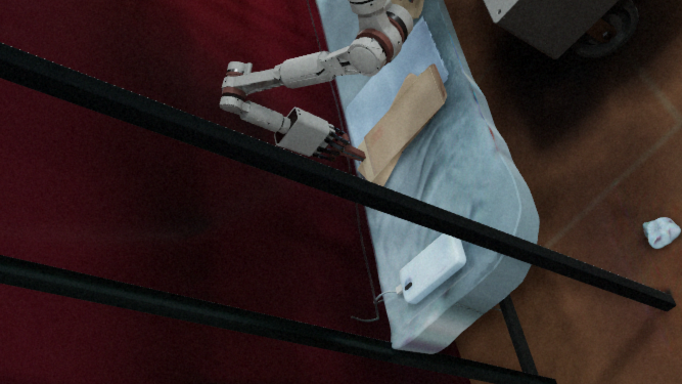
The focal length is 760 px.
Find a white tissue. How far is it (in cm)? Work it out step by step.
Position in the image: (667, 228)
Edges: (647, 238), (675, 224)
Size in the image = sqrt((675 - 647)**2 + (238 - 224)**2) = 31 px
Real size ~ 6.4 cm
Depth = focal length * real size / size in the image = 760 * 6.4 / 31 = 156.9 cm
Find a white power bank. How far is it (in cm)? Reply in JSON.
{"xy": [450, 250], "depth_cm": 134.8}
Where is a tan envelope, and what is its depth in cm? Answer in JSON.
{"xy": [402, 123], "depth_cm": 159.5}
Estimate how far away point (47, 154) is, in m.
1.510
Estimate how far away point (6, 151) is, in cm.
144.8
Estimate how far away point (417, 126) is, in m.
1.550
